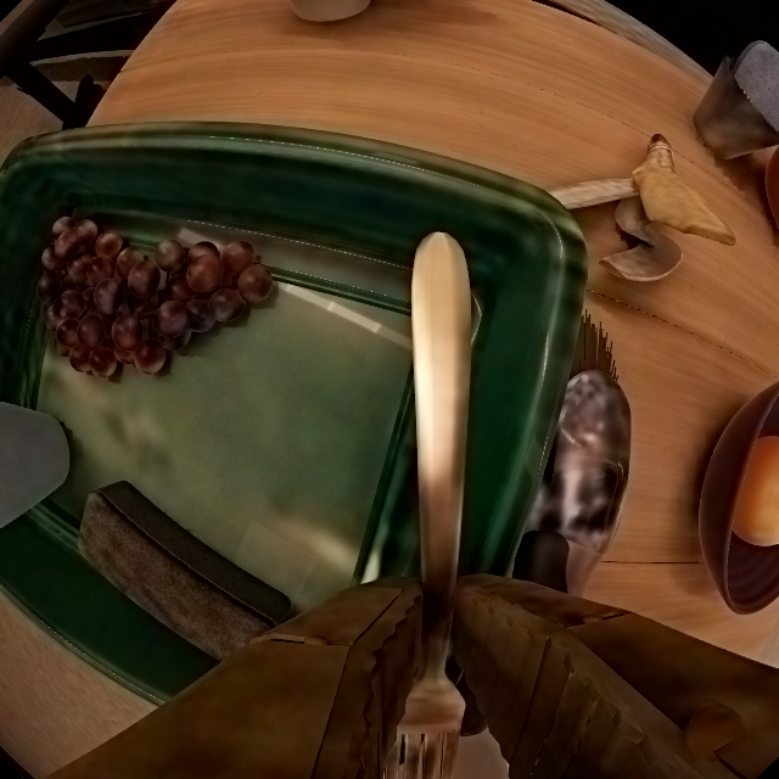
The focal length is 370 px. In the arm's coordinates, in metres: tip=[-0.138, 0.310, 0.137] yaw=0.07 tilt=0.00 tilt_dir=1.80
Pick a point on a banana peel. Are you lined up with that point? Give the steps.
Banana peel: at (691, 212)
Spot straight below the gripper: (411, 492)
Gap right in the image ≈ 0.122 m
Gap up in the image ≈ 0.129 m
Image right, in the arm's axes = (cos(yaw), sin(yaw)) = (cos(0.07), sin(0.07)) = (0.998, 0.070)
Image up, in the arm's axes = (-sin(yaw), cos(yaw)) = (-0.070, 0.998)
Move = gap right × image right + gap up × image up = 0.122 × (0.998, 0.070) + 0.129 × (-0.070, 0.998) = (0.113, 0.137) m
New position = tip + move = (-0.138, 0.310) + (0.113, 0.137) = (-0.025, 0.447) m
Distance to move = √(0.113² + 0.137²) = 0.178 m
Lined up (within 0.02 m)? 0.178 ≥ 0.02, so no
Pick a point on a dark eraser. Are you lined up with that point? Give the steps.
Dark eraser: at (132, 530)
Spot straight below the gripper: (411, 492)
Gap right in the image ≈ -0.142 m
Gap up in the image ≈ -0.020 m
Image right, in the arm's axes = (cos(yaw), sin(yaw)) = (cos(0.07), sin(0.07)) = (0.998, 0.070)
Image up, in the arm's axes = (-sin(yaw), cos(yaw)) = (-0.070, 0.998)
Move = gap right × image right + gap up × image up = -0.142 × (0.998, 0.070) + (-0.020) × (-0.070, 0.998) = (-0.140, -0.030) m
New position = tip + move = (-0.138, 0.310) + (-0.140, -0.030) = (-0.278, 0.280) m
Distance to move = √((-0.140)² + (-0.030)²) = 0.143 m
Lined up (within 0.02 m)? 0.143 ≥ 0.02, so no
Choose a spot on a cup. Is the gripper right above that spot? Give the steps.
Cup: at (711, 127)
Spot straight below the gripper: (411, 492)
Gap right in the image ≈ 0.253 m
Gap up in the image ≈ 0.264 m
Image right, in the arm's axes = (cos(yaw), sin(yaw)) = (cos(0.07), sin(0.07)) = (0.998, 0.070)
Image up, in the arm's axes = (-sin(yaw), cos(yaw)) = (-0.070, 0.998)
Move = gap right × image right + gap up × image up = 0.253 × (0.998, 0.070) + 0.264 × (-0.070, 0.998) = (0.234, 0.281) m
New position = tip + move = (-0.138, 0.310) + (0.234, 0.281) = (0.096, 0.591) m
Distance to move = √(0.234² + 0.281²) = 0.366 m
Lined up (within 0.02 m)? 0.366 ≥ 0.02, so no
